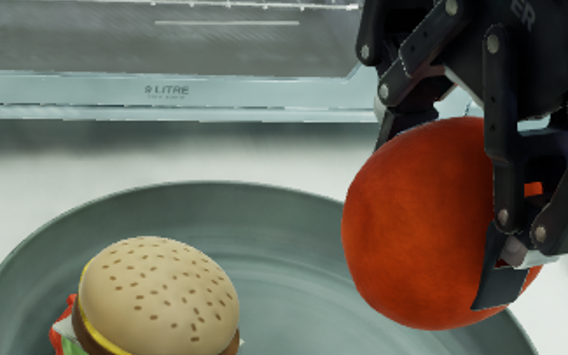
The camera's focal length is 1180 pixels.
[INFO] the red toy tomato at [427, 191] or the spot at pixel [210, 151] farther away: the spot at pixel [210, 151]
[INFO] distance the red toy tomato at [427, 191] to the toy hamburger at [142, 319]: 5.1 inches
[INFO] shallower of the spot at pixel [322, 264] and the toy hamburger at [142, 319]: the toy hamburger at [142, 319]
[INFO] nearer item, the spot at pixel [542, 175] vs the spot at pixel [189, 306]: the spot at pixel [542, 175]
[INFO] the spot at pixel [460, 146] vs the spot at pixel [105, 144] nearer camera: the spot at pixel [460, 146]
